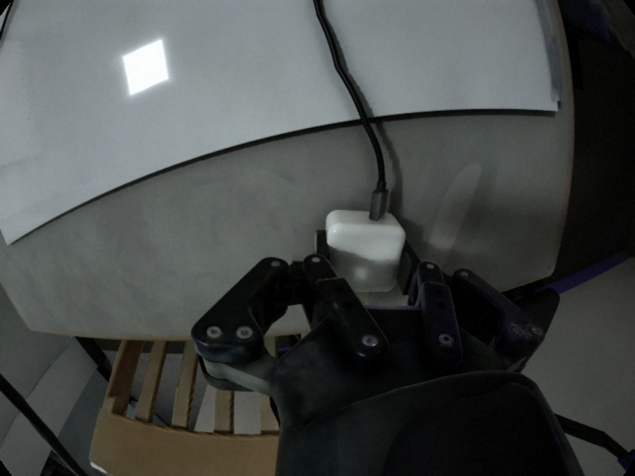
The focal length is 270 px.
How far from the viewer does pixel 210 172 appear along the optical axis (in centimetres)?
16.0

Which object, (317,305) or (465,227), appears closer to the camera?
(317,305)

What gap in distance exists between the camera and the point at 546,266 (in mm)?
201

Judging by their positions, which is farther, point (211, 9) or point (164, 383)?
point (164, 383)

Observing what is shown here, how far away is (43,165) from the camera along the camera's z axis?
0.140 metres

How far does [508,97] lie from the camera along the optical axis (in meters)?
0.129

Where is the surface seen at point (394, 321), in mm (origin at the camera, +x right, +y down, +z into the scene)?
(28, 30, 91)

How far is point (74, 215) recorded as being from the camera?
0.167m

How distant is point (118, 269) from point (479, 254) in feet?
1.018

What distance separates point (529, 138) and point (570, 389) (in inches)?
48.45

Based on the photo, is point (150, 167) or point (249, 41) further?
point (150, 167)

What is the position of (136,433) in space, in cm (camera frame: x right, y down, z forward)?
(-24.0, 25.9, 22.7)

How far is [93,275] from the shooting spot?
19.3 centimetres

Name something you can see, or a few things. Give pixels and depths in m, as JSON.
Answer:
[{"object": "black charging cable", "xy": [327, 35], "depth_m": 0.115}]

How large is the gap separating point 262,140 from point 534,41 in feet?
0.691

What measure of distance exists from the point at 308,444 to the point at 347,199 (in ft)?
0.481

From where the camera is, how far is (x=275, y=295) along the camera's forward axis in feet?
0.386

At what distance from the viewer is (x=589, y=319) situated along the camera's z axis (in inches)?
33.46
